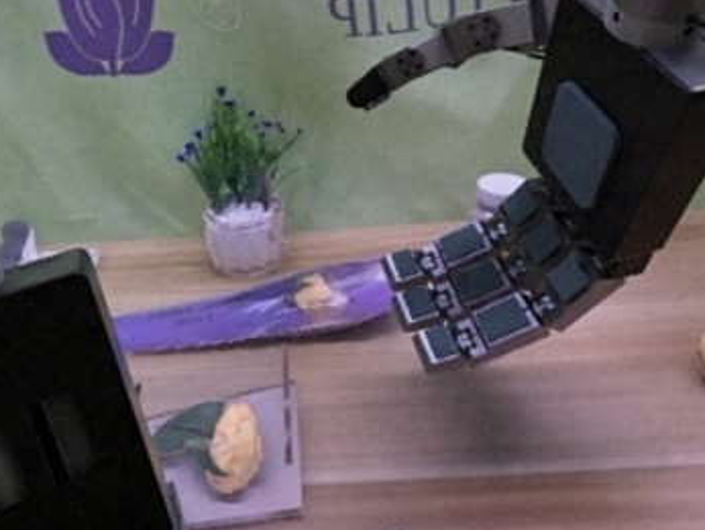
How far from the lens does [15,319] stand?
197mm

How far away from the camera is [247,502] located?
16.16 inches

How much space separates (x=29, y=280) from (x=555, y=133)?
0.284 meters

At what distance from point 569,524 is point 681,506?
0.074 metres

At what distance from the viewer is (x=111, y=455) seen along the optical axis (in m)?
0.228

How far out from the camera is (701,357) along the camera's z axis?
19.23 inches

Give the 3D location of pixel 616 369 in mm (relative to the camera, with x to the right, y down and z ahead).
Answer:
(213, 78, 510)

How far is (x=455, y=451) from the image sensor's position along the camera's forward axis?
0.446m

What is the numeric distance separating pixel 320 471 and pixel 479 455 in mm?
114

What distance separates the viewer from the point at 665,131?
25.9cm

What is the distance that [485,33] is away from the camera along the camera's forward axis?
1.050 ft

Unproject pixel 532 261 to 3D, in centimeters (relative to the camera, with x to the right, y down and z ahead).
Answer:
(11.9, -0.8, 40.2)

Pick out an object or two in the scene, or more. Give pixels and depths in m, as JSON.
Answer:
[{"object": "purple bouquet sleeve", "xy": [300, 296], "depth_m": 0.543}, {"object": "flower pot", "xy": [247, 227], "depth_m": 0.607}]

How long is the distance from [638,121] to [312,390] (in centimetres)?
32.8

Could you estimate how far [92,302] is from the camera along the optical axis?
20.7cm
